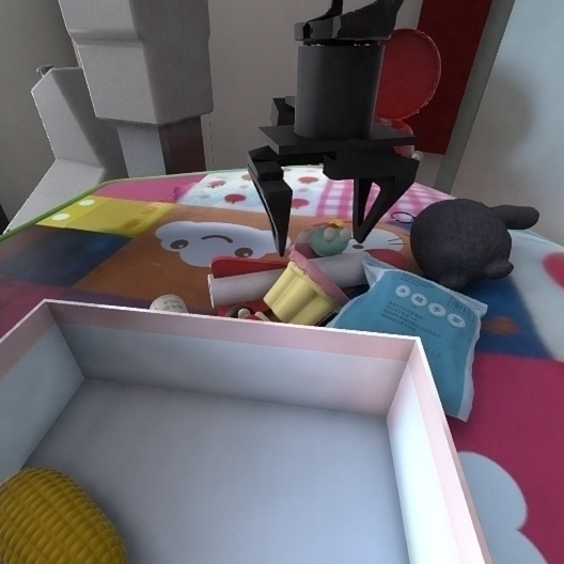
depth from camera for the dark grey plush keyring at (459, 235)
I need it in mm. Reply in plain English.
260 mm or so.

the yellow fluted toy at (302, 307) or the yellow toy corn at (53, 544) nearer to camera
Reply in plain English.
The yellow toy corn, I think.

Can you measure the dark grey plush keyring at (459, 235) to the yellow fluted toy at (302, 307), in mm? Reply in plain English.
My estimate is 142 mm.

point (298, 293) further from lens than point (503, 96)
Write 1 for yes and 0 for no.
0

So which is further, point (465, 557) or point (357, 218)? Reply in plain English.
It would be point (357, 218).

